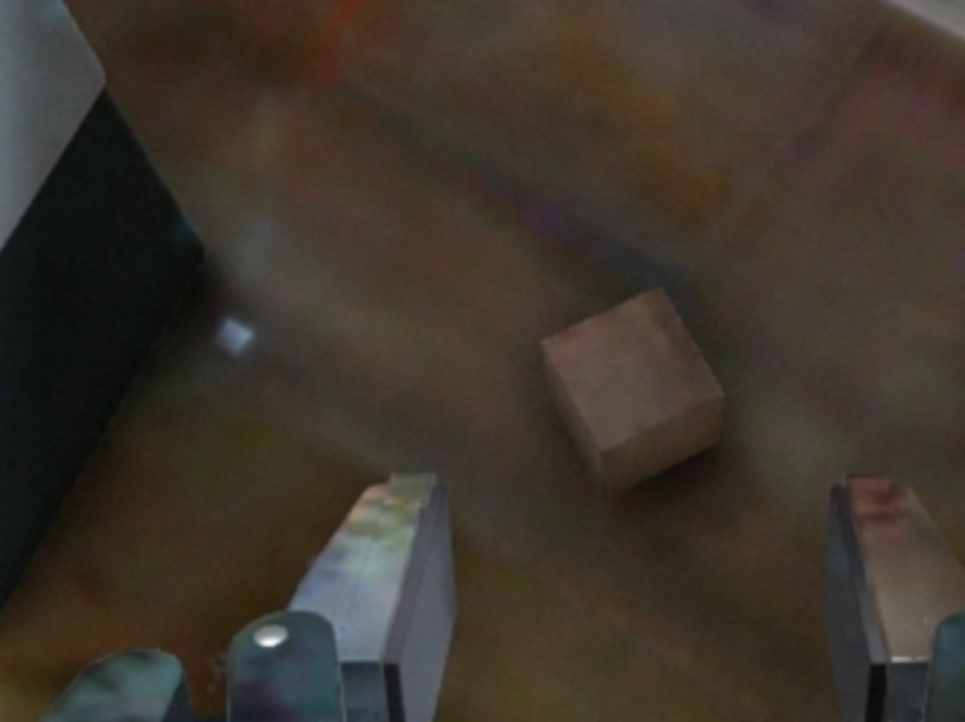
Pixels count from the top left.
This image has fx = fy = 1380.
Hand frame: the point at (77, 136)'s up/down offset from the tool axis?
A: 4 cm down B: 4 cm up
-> B
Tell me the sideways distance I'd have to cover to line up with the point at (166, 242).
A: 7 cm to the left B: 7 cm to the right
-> A
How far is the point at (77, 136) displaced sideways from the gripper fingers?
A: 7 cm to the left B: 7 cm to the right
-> A
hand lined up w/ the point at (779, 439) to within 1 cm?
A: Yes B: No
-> B
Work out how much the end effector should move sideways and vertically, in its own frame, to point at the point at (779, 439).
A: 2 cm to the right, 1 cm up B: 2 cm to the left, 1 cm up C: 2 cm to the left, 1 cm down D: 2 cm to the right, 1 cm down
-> D
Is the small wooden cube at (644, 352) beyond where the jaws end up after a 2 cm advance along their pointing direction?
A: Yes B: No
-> A
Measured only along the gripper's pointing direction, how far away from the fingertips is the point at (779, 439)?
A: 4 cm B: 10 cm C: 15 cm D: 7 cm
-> A
